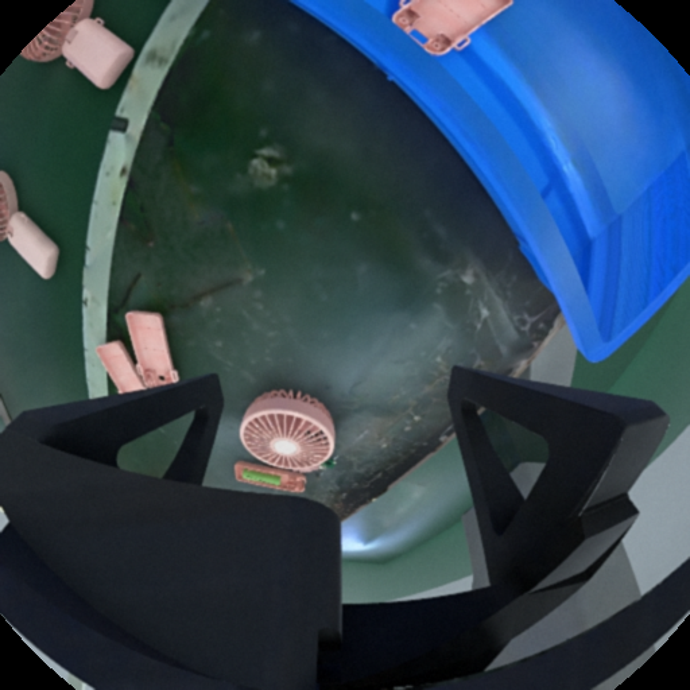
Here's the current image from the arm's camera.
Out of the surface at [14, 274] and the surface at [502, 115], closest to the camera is the surface at [502, 115].
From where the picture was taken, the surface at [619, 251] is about 0.16m away.
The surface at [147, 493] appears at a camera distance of 0.03m.
